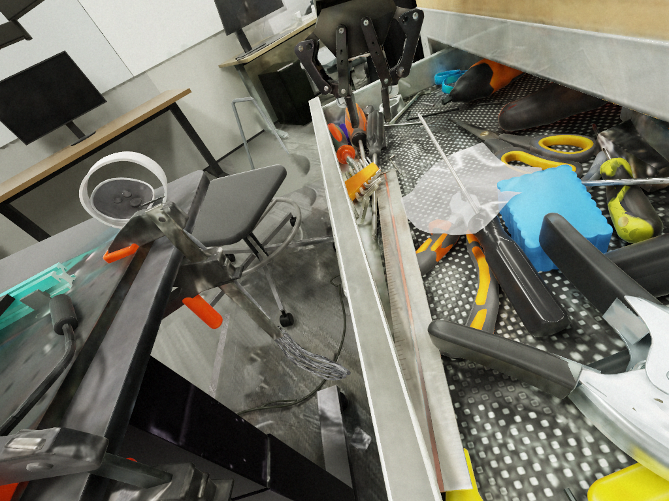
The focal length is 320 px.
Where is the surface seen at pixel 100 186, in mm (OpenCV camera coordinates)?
(-291, -79, 395)

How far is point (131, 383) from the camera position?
231 millimetres

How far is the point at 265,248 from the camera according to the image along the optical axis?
4.758 ft

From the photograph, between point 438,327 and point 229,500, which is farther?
point 229,500

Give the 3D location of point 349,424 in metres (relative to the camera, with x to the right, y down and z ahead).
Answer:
(0.045, 0.508, 0.926)

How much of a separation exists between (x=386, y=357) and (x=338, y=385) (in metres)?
0.96

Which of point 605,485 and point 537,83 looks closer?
point 605,485

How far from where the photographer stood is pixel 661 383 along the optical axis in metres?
0.12

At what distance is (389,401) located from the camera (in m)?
0.14

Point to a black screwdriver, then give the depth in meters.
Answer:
[541,299], 0.177 meters

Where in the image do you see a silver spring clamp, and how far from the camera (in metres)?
(617, 404), 0.122 metres

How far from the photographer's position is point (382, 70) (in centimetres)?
34.1

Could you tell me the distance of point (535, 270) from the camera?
0.619ft

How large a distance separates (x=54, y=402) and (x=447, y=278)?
292 mm

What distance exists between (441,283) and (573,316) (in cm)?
8.0

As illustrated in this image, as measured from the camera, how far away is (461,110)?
418 mm

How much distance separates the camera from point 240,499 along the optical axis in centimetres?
46.4

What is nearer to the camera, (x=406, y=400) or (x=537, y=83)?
(x=406, y=400)

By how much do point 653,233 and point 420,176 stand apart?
19.8 centimetres
